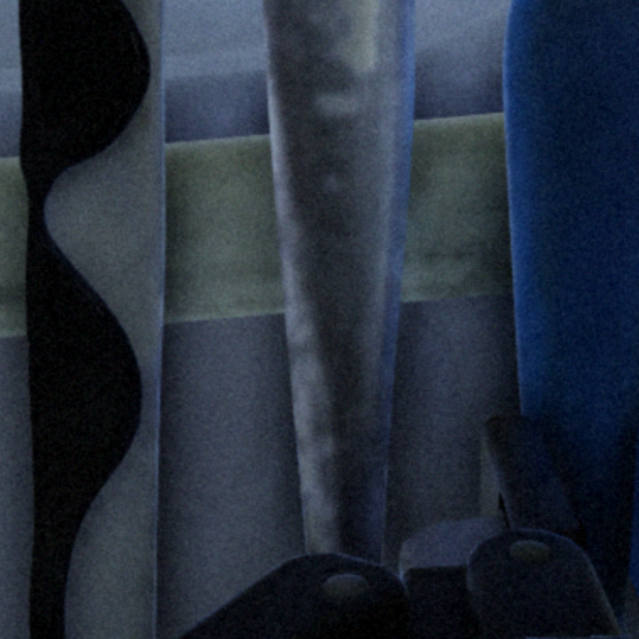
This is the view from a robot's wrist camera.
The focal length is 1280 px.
Gripper aimed at the silver fork at (343, 44), within 4 cm?
A) Yes
B) No
=> B) No
if the hand moves 0.79 cm straight ahead, does it still fall short of the silver fork at (343, 44)
A) Yes
B) No
=> A) Yes
